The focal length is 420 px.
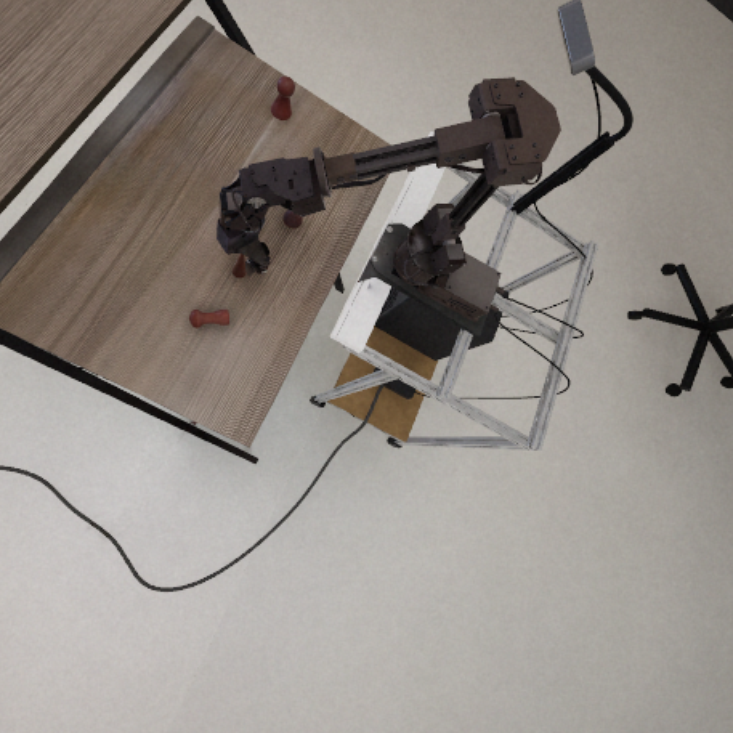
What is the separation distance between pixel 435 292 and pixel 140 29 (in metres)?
0.60

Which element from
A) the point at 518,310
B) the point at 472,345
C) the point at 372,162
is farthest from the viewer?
the point at 472,345

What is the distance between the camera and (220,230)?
49.4 centimetres

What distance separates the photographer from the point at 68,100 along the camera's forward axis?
49.5cm

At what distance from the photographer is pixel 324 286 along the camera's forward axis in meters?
0.72

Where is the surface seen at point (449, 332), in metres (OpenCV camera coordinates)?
(0.227, -0.096, 1.169)

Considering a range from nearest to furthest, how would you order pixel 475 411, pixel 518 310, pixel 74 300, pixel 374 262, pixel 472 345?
1. pixel 74 300
2. pixel 374 262
3. pixel 475 411
4. pixel 518 310
5. pixel 472 345

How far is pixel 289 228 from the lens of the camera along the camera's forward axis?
2.327ft

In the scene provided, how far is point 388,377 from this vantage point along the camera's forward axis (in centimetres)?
82.3

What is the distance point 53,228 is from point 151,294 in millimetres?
166

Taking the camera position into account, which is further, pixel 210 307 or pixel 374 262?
pixel 374 262

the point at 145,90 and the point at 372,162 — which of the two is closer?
the point at 372,162

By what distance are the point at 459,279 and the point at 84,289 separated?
1.981 ft

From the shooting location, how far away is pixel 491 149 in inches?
16.12

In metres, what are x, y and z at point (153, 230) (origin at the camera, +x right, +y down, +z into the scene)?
(-0.334, -0.214, 0.630)

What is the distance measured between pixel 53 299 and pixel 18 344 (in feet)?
0.31

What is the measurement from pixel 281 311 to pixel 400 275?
231 mm

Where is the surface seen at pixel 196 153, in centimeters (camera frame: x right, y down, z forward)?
(-28.5, -36.0, 67.2)

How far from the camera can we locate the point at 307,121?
2.476ft

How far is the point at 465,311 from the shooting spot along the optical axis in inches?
31.26

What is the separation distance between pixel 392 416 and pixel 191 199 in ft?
2.83

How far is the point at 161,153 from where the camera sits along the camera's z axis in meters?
0.65

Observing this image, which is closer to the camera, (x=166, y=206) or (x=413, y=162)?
(x=413, y=162)
